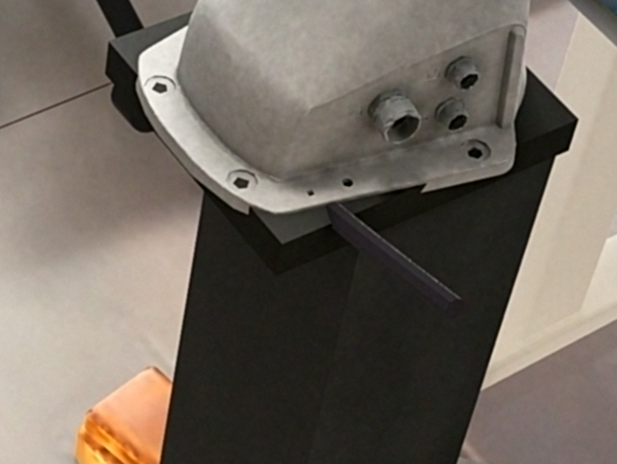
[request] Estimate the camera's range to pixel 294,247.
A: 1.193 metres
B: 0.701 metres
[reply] A
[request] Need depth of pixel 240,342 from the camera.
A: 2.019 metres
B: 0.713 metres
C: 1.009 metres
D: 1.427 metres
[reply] D
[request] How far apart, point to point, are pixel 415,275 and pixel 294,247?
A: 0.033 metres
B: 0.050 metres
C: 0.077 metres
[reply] C
